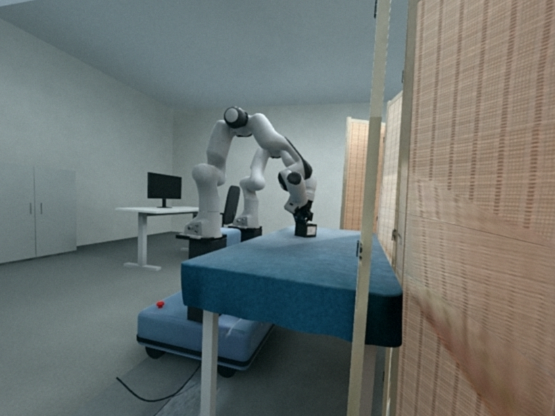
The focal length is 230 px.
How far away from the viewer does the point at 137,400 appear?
1.077m

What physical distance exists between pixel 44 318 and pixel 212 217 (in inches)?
64.23

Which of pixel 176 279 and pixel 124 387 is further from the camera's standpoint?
pixel 176 279

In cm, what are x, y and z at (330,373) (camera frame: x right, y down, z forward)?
(31.1, 95.0, 120.5)

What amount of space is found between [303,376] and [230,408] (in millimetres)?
398

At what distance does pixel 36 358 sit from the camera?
4.506ft

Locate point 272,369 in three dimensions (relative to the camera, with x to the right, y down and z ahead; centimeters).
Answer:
(-1.3, 93.3, 124.6)

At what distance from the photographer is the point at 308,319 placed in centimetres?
64.3

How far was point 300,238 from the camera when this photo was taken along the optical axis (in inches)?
56.53

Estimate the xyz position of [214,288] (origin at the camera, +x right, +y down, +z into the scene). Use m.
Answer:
(-0.195, 0.277, 0.763)

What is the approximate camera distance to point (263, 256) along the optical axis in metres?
0.945

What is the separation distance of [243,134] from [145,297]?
1.816m

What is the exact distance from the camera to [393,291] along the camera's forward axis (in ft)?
1.954

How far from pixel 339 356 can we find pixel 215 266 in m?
1.106

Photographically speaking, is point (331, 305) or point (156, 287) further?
point (156, 287)

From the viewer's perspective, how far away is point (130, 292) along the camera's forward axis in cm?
228.2

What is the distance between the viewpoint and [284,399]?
41.38 inches

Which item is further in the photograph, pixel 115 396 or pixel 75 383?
pixel 75 383

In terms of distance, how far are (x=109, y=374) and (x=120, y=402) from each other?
23.6 centimetres

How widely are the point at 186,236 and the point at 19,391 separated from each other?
101.2 cm

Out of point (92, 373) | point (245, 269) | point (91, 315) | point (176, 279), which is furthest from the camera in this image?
point (176, 279)

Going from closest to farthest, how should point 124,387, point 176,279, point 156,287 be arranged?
point 124,387 < point 156,287 < point 176,279

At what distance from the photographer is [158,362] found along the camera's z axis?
1.323m
